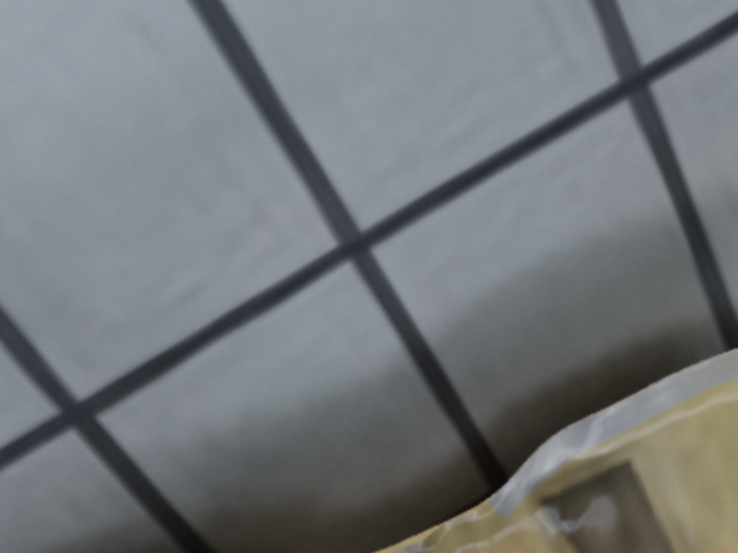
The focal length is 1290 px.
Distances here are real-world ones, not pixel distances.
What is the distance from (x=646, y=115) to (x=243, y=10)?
51mm

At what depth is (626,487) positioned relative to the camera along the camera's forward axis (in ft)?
0.53

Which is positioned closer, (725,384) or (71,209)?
(71,209)

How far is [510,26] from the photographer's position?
14.5 cm

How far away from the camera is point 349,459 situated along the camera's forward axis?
168mm

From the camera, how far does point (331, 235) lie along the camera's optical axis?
0.15 m

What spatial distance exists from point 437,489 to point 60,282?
0.199 ft

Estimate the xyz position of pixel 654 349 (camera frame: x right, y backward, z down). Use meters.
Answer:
(0.039, -0.174, 0.010)

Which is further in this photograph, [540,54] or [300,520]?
[300,520]

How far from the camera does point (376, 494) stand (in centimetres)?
17.3

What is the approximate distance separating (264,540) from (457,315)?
0.132 ft

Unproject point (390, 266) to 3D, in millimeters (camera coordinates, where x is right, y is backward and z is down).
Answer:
(3, -156, -1)

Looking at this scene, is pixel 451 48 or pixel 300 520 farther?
pixel 300 520

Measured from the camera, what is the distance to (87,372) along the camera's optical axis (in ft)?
0.49

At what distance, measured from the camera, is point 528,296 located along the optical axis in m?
0.16

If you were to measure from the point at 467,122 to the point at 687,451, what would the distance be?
0.05m

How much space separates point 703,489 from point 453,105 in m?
0.06

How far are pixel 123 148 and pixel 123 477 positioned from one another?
0.144ft

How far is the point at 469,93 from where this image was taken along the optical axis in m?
0.15

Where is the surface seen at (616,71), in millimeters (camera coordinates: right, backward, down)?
(29, -152, -24)

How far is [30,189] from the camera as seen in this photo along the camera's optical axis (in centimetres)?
13.8
